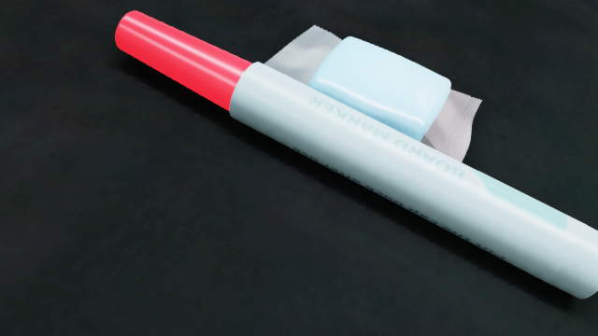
> Q: distance between the marker @ column 322, row 131 and the spot at pixel column 515, row 260? (Unit: cm) Answer in JSON.
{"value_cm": 5.8}
> What's the depth to the spot at pixel column 345, row 129? (Unit: cm) Answer in JSON.
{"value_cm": 13.5}
> For the spot at pixel column 515, row 260 and the spot at pixel column 358, row 101, whose distance to the camera is larger? Answer in JSON.
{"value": "spot at pixel column 358, row 101"}
> Depth of the marker @ column 322, row 131 from the viewer? (Unit: cm) Answer in JSON.
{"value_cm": 13.6}
> How far back from the lens is the spot at pixel column 230, row 71? (Unit: cm) Answer in JSON.
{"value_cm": 14.3}
